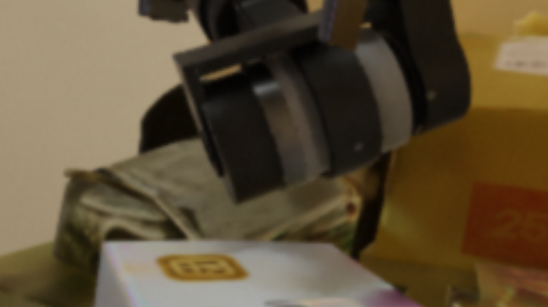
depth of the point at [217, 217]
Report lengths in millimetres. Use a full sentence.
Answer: The point at [217, 217] sits 489 millimeters from the camera.
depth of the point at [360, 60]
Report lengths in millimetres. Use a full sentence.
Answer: The point at [360, 60] sits 355 millimeters from the camera.
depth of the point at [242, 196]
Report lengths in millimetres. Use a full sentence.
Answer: The point at [242, 196] sits 358 millimeters from the camera.
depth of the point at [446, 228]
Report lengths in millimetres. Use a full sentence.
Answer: The point at [446, 228] sits 698 millimeters from the camera.
